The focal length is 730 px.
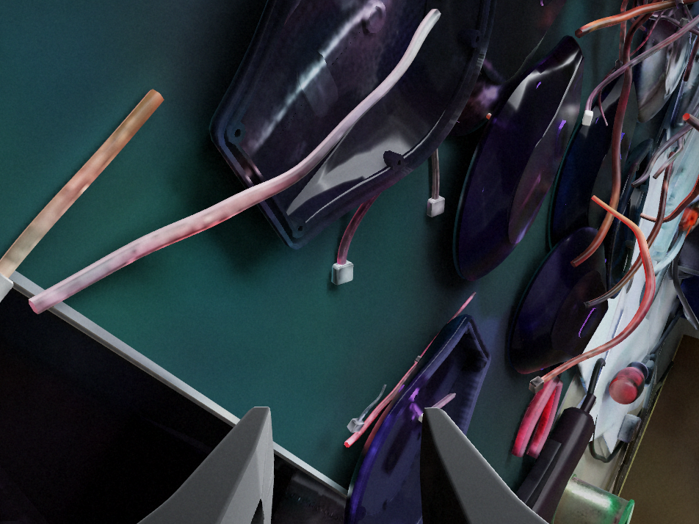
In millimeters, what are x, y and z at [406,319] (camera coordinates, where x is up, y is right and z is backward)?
(-24, 24, -302)

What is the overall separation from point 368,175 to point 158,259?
75 millimetres

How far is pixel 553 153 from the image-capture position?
329 mm

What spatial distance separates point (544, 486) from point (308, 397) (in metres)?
0.32

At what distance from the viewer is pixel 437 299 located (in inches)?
12.67

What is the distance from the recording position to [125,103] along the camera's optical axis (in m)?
0.16

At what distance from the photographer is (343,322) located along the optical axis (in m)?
0.26

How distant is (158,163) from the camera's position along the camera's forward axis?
0.559 feet

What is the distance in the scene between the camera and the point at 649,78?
1.552 feet

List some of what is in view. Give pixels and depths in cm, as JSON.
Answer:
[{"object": "purple plastic shell", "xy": [540, 125], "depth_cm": 30.2}, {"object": "pink handled pliers", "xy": [553, 390], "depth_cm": 49.1}]

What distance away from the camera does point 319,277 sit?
24.0 centimetres

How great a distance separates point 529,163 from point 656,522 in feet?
2.65

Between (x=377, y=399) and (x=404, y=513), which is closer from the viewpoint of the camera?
(x=377, y=399)

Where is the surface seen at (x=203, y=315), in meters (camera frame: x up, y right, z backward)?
(-0.015, -0.040, -0.199)

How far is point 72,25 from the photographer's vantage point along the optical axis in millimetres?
143

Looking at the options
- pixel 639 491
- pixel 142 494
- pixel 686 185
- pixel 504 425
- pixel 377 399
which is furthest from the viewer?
pixel 142 494

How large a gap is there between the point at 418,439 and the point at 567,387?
0.27m

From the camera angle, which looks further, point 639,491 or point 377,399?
point 639,491
